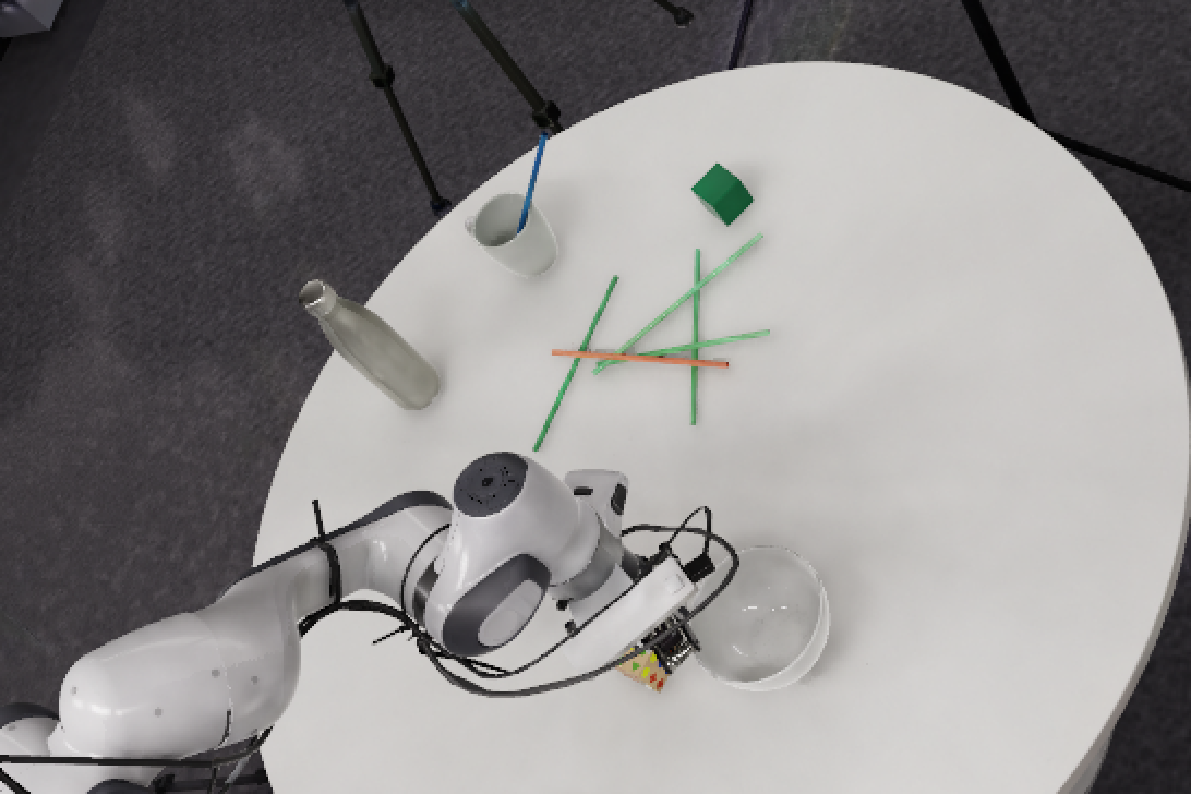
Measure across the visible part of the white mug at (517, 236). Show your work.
True span ≈ 12.1 cm
Edge pixels: (484, 202), (549, 268)
Span in the image = √((549 − 484)² + (268 − 202)²) = 93 px
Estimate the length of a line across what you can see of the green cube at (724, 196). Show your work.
True span ≈ 6.7 cm
Edge pixels: (704, 176), (741, 213)
Span in the image = √((741 − 704)² + (213 − 176)²) = 52 px
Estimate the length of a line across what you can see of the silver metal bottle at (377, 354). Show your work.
True span ≈ 6.9 cm
Edge pixels: (360, 374), (397, 333)
Span in the image = √((397 − 360)² + (374 − 333)²) = 55 px
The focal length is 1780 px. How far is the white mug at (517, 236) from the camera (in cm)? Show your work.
Depth = focal length × true span ÷ span in the image = 1780 × 12.1 ÷ 93 = 231.6 cm
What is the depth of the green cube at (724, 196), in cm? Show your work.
Depth = focal length × true span ÷ span in the image = 1780 × 6.7 ÷ 52 = 229.3 cm
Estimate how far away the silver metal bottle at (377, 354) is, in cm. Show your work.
Depth = focal length × true span ÷ span in the image = 1780 × 6.9 ÷ 55 = 223.3 cm
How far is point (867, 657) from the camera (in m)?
1.863
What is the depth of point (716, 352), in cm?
216.8
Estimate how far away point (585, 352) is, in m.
2.221
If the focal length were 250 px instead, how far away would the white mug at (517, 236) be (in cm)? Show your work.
Depth = focal length × true span ÷ span in the image = 250 × 12.1 ÷ 93 = 32.5 cm
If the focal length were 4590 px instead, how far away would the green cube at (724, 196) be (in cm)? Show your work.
Depth = focal length × true span ÷ span in the image = 4590 × 6.7 ÷ 52 = 591.4 cm
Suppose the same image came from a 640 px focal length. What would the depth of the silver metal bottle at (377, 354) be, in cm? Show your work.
Depth = focal length × true span ÷ span in the image = 640 × 6.9 ÷ 55 = 80.3 cm
